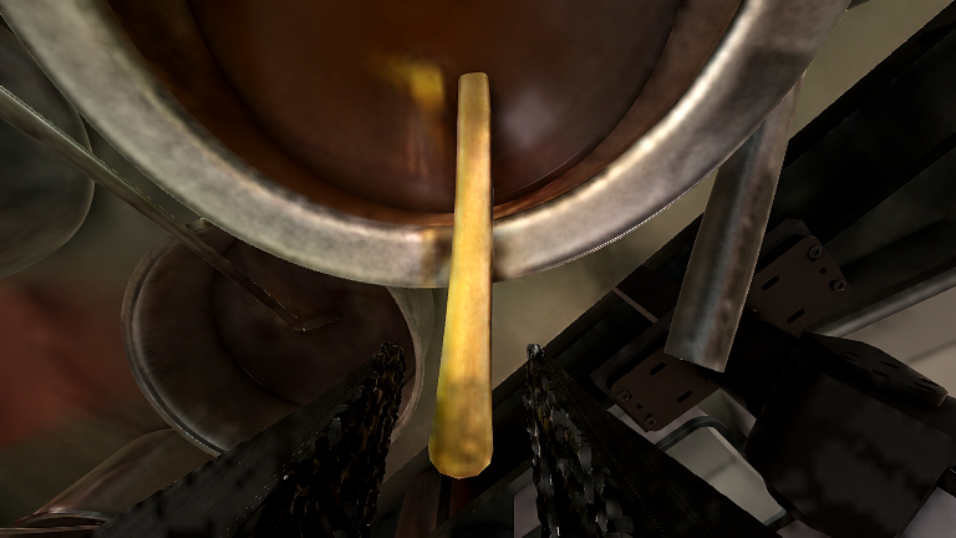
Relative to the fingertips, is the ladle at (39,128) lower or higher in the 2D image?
Higher.

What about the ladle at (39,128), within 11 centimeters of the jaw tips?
No.

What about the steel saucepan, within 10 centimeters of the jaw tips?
No.

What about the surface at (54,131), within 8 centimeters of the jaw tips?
No.

